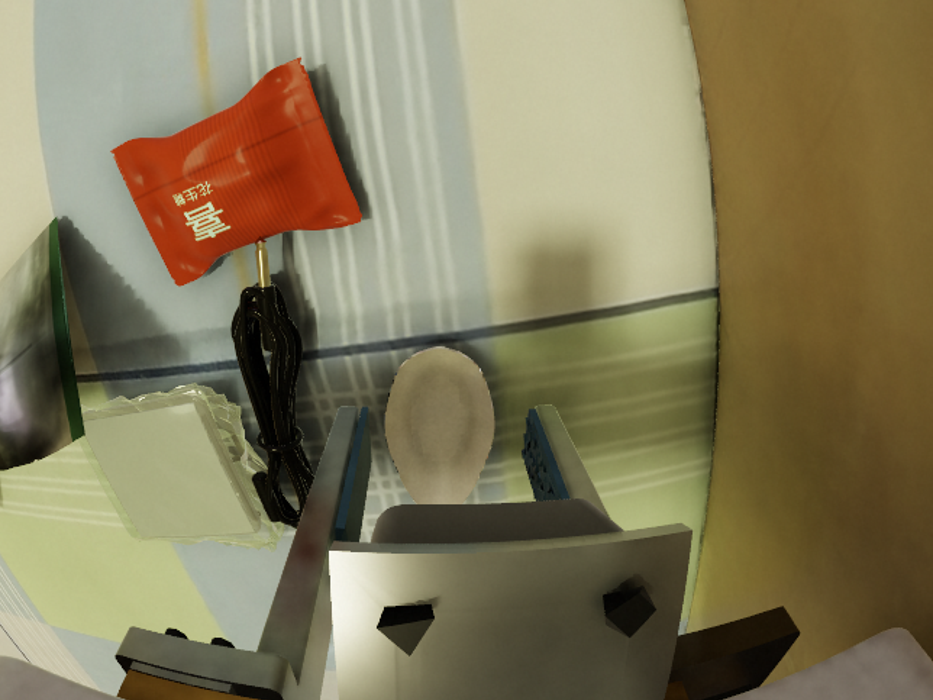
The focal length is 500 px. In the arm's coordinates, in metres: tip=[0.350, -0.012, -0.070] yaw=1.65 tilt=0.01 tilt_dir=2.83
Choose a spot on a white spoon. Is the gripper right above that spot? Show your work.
White spoon: at (417, 434)
Going straight down, the gripper lands at: (445, 415)
Gap right in the picture ≈ -0.010 m
Gap up in the picture ≈ -0.007 m
Picture right, in the arm's axes = (cos(yaw), sin(yaw)) = (cos(1.65), sin(1.65)) = (-0.079, 0.997)
Picture up, in the arm's axes = (-sin(yaw), cos(yaw)) = (-0.997, -0.079)
Move = gap right * picture right + gap up * picture up = -0.010 * (-0.079, 0.997) + (-0.007) * (-0.997, -0.079) = (0.008, -0.009) m
New position = tip + move = (0.350, -0.012) + (0.008, -0.009) = (0.358, -0.021) m
Distance to move = sqrt(0.008^2 + (-0.009)^2) = 0.012 m
Lined up (within 0.02 m)? 0.012 < 0.02, so yes
